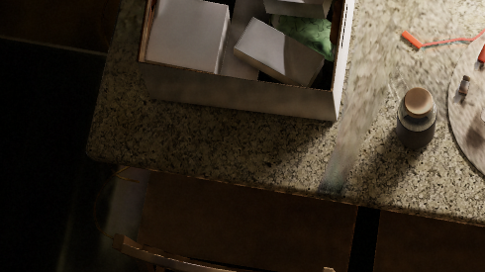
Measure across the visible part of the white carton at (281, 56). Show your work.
Real size ≈ 17.1 cm
Edges: (241, 35), (316, 76)
Size in the image = sqrt((316 - 241)^2 + (76 - 35)^2) = 85 px
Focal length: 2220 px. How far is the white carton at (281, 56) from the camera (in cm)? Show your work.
Distance from the camera = focal length * real size / size in the image = 2220 * 17.1 / 85 = 446.6 cm
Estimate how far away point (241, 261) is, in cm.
483.9
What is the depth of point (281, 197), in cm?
487.9
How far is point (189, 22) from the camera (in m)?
4.40
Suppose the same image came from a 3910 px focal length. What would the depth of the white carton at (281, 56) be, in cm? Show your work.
Distance from the camera = focal length * real size / size in the image = 3910 * 17.1 / 85 = 786.6 cm
